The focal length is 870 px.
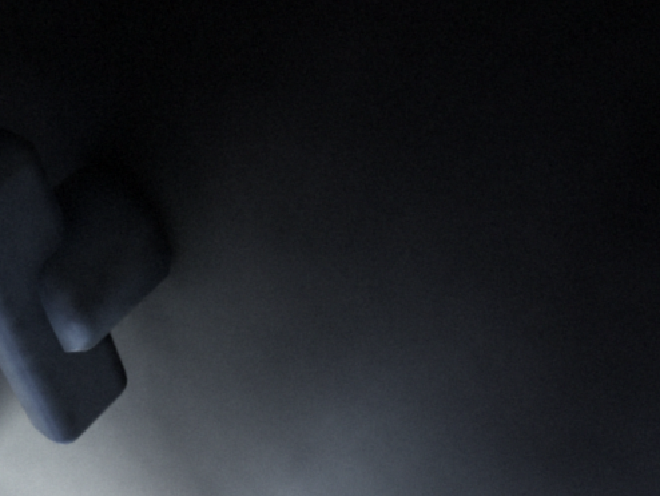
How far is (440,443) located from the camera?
14.4 cm

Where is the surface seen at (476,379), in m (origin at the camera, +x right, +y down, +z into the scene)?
(0.021, 0.019, 0.126)

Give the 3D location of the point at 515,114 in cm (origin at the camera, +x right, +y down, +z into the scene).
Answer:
(1.9, -1.4, 9.1)

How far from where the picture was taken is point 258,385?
0.571 feet

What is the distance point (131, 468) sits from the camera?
27.6cm

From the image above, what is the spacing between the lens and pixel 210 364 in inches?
7.17

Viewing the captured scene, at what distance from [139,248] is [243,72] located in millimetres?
49

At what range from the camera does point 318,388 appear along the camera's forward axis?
6.24 inches

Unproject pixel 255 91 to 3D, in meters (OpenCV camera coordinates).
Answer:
(-0.010, -0.021, 0.114)

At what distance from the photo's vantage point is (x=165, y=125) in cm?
13.3

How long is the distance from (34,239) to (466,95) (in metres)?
0.08

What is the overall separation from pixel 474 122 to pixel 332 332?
0.06 m

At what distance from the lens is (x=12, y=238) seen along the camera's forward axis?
13.3 cm

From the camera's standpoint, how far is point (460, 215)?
10.6cm

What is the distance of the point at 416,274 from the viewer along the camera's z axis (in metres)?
0.12

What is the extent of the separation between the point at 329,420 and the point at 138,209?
0.05 metres

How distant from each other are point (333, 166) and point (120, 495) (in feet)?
0.76

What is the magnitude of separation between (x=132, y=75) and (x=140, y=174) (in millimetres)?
23
